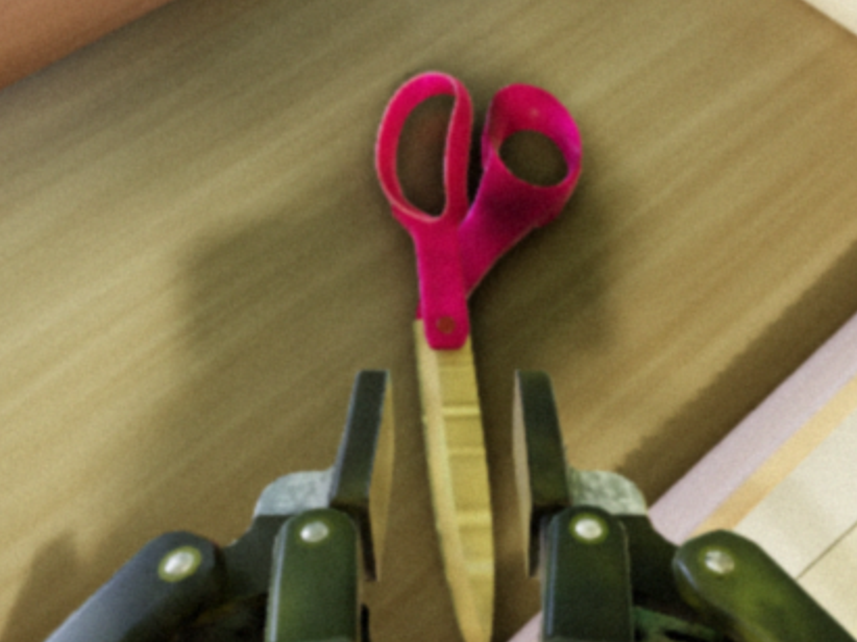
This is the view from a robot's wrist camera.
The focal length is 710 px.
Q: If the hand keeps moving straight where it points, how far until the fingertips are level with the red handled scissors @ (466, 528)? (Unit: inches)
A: 1.3 inches from the fingertips.
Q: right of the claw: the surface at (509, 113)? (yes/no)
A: yes
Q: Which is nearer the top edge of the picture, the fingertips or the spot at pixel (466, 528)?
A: The fingertips are closer to the top edge than the spot at pixel (466, 528).
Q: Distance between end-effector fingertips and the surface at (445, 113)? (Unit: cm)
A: roughly 18.0 centimetres
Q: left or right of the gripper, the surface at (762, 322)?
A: Right, no doubt.
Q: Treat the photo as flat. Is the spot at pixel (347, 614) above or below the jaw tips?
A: The spot at pixel (347, 614) appears below the jaw tips in the photo.
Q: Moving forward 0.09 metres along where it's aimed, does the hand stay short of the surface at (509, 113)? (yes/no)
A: yes
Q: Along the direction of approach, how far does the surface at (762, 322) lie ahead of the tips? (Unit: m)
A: 0.096 metres ahead.
